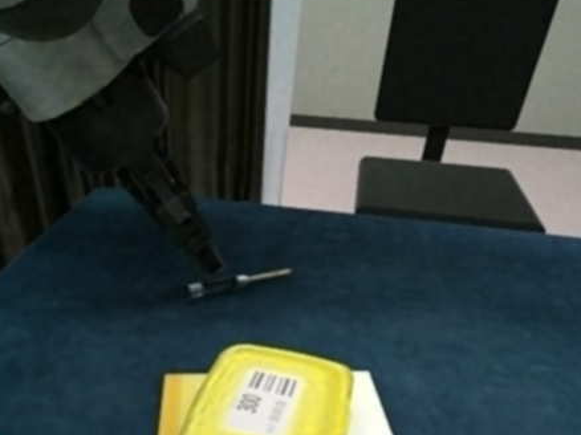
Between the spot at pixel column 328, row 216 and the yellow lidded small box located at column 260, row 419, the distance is 41.5 centimetres.
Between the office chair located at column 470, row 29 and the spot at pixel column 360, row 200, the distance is 56.3 centimetres.
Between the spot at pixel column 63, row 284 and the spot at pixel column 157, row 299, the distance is 9.3 centimetres.
